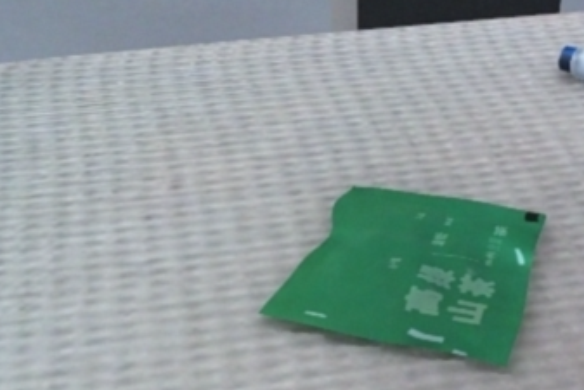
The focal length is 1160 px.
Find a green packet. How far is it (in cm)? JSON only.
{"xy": [454, 250], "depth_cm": 43.6}
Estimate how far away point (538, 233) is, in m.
0.454
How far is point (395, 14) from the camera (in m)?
0.774
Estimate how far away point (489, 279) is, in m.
0.426
